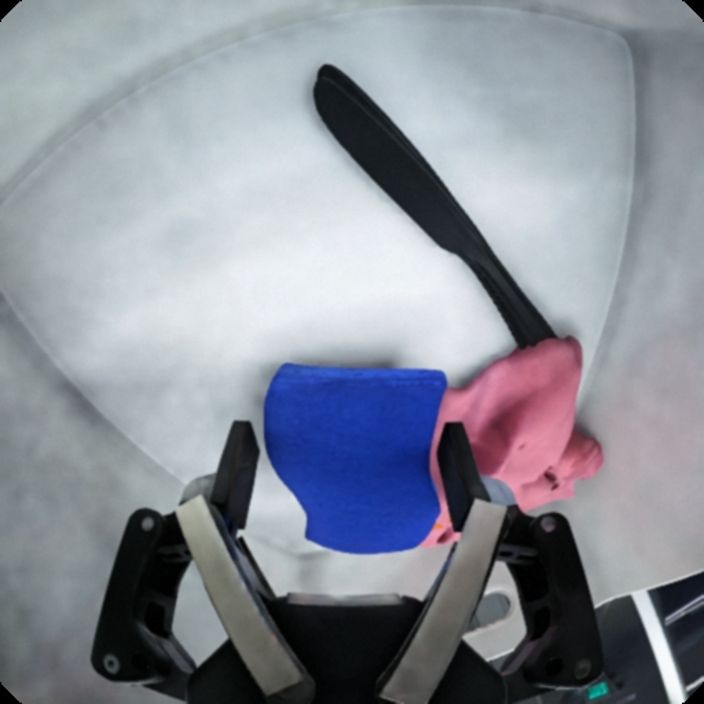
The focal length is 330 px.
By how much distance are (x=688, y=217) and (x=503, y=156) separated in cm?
8.7

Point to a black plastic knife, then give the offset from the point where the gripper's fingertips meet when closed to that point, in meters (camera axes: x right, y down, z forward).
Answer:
(358, 131), offset (0.003, -0.086, -0.063)

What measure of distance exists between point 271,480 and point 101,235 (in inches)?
6.11

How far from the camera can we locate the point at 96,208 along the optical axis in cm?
7.1

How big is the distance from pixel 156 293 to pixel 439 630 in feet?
0.406

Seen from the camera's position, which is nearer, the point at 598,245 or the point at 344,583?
the point at 598,245

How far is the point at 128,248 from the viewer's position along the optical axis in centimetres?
8.2

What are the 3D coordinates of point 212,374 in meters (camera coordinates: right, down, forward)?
(-0.054, 0.009, 0.121)

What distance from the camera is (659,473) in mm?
127

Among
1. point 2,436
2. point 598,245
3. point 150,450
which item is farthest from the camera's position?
point 150,450

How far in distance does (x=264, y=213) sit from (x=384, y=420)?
78 mm

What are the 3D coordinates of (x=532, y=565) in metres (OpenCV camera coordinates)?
(0.064, 0.076, 0.089)

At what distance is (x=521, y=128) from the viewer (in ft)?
0.262

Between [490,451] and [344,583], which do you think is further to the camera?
[344,583]

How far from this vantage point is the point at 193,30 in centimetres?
4.0

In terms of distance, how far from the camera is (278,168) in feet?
0.259

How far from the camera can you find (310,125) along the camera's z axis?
73 mm

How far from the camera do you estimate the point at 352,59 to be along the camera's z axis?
0.204 ft
